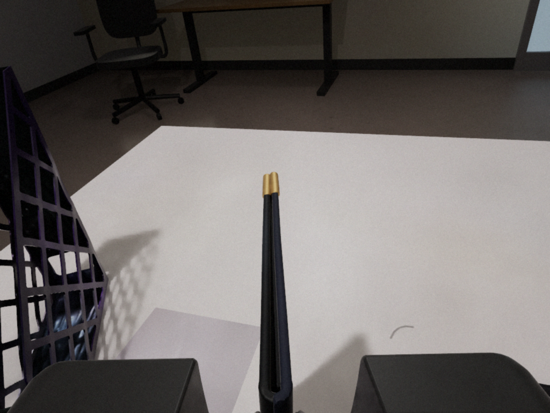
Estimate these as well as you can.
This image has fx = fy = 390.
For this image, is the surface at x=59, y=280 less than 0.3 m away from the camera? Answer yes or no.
no

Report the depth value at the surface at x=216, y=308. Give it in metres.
The camera is 0.497 m from the surface at x=216, y=308.

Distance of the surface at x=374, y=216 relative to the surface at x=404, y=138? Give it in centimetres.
~29.3 cm

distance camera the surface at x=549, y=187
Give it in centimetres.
64.0 cm or so.

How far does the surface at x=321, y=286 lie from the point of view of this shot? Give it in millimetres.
The depth is 511 mm.

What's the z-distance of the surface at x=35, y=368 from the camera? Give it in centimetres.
About 44.6 cm from the camera.

